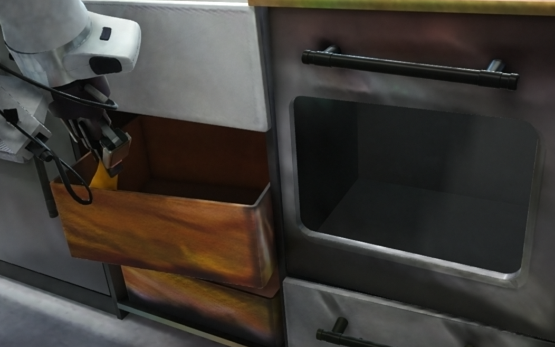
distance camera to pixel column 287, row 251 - 78.9 cm
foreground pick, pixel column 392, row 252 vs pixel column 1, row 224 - pixel column 392, row 252
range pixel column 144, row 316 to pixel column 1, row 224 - 33.1 cm
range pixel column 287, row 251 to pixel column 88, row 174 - 31.9 cm
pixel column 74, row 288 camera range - 108.6 cm
